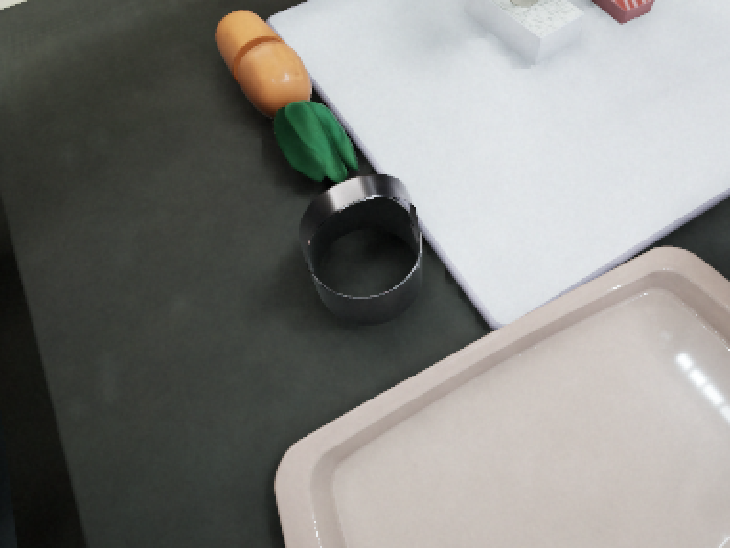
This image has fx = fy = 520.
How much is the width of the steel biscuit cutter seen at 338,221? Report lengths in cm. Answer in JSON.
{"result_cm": 5.5}
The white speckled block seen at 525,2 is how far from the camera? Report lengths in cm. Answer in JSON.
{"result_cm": 32.2}
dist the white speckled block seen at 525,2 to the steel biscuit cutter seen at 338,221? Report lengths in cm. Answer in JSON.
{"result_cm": 18.5}
